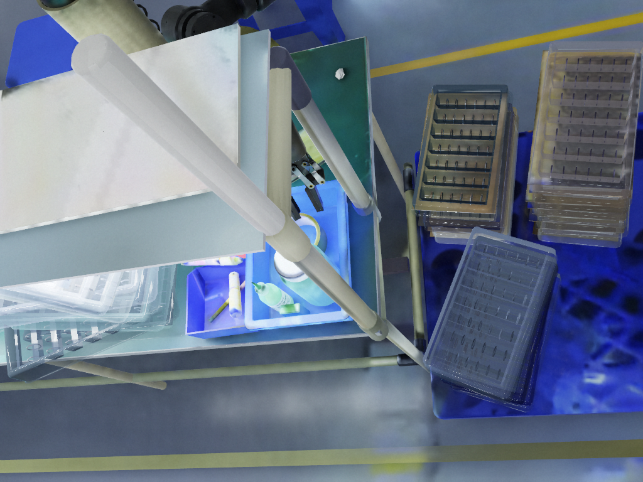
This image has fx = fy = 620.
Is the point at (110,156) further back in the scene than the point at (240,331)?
no
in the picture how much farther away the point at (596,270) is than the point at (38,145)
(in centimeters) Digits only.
76.7
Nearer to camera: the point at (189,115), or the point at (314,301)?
point at (189,115)
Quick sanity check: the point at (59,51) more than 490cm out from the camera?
no
